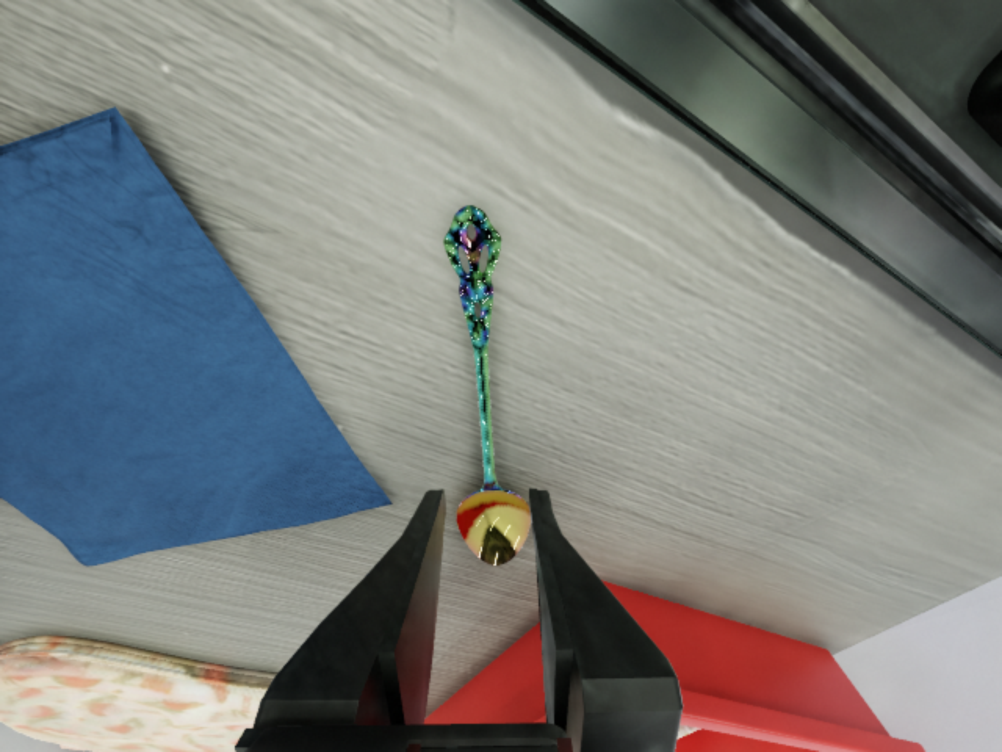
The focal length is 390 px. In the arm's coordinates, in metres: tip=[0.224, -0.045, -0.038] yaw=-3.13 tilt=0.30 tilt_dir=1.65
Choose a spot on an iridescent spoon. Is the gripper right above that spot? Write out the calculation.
Iridescent spoon: pixel (492, 524)
Where the gripper would land: (489, 451)
Offset right in the picture ~ 0.000 m
Offset up in the picture ~ -0.071 m
Picture right, in the arm's axes = (cos(yaw), sin(yaw)) = (cos(-3.13), sin(-3.13)) = (-1.000, -0.012)
Picture up, in the arm's axes = (-sin(yaw), cos(yaw)) = (0.012, -1.000)
Move = offset right * picture right + offset up * picture up = 0.000 * (-1.000, -0.012) + (-0.071) * (0.012, -1.000) = (-0.001, 0.071) m
Target = tip + move = (0.224, -0.045) + (-0.001, 0.071) = (0.223, 0.026) m
Length of the move = sqrt((-0.001)**2 + 0.071**2) = 0.071 m
Lined up (within 0.02 m)? 0.071 >= 0.02, so no
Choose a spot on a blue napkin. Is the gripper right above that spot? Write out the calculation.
Blue napkin: pixel (116, 401)
Where the gripper would land: (489, 451)
Offset right in the picture ~ -0.175 m
Offset up in the picture ~ 0.024 m
Picture right, in the arm's axes = (cos(yaw), sin(yaw)) = (cos(-3.13), sin(-3.13)) = (-1.000, -0.012)
Picture up, in the arm's axes = (-sin(yaw), cos(yaw)) = (0.012, -1.000)
Move = offset right * picture right + offset up * picture up = -0.175 * (-1.000, -0.012) + 0.024 * (0.012, -1.000) = (0.175, -0.022) m
Target = tip + move = (0.224, -0.045) + (0.175, -0.022) = (0.399, -0.067) m
Length of the move = sqrt(0.175**2 + (-0.022)**2) = 0.176 m
Lined up (within 0.02 m)? 0.176 >= 0.02, so no
